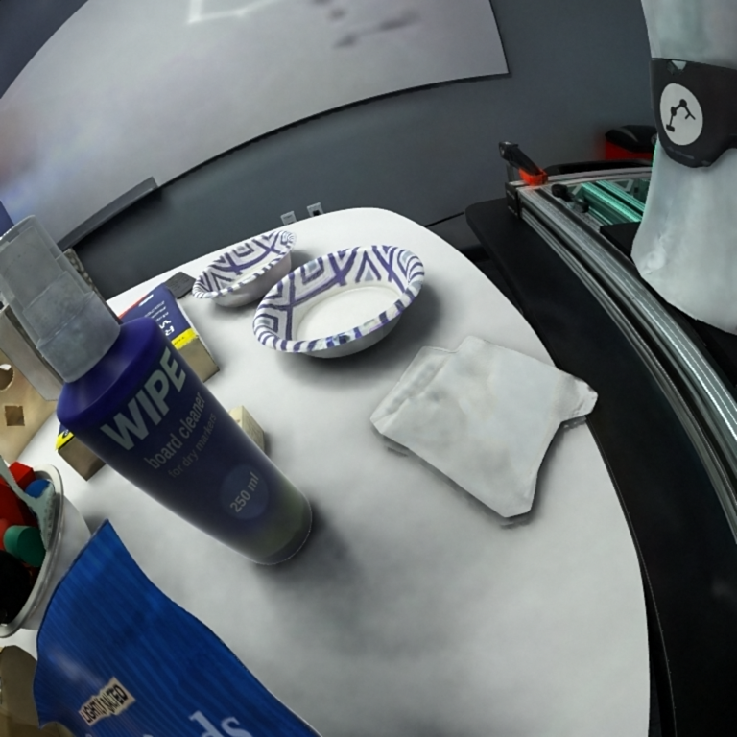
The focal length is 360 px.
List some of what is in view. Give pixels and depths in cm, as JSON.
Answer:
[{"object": "patterned paper bowl", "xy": [347, 287], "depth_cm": 34.9}, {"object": "purple spray bottle", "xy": [263, 522], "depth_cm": 15.0}, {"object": "white napkin", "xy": [501, 408], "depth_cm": 19.6}]

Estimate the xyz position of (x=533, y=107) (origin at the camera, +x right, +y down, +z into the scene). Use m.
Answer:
(0.732, -1.159, 1.187)

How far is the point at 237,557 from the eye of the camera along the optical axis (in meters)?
0.183

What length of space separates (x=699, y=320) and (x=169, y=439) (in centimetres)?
26.1

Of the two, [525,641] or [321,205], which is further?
[321,205]

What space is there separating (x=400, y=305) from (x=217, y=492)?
0.556 feet

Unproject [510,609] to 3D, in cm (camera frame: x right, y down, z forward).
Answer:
(6.3, 10.8, 12.7)

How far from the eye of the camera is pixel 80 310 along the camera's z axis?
0.274 feet

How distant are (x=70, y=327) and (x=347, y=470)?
165 mm

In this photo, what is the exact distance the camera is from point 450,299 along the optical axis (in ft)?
0.971

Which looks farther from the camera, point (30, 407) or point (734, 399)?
point (30, 407)

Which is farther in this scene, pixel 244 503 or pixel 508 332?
pixel 508 332

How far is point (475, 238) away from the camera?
1688 millimetres

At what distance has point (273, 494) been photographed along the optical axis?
156 millimetres

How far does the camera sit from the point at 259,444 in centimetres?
23.1

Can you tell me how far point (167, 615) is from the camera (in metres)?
0.054

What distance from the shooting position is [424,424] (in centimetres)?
20.0

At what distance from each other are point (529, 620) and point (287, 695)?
0.391 ft
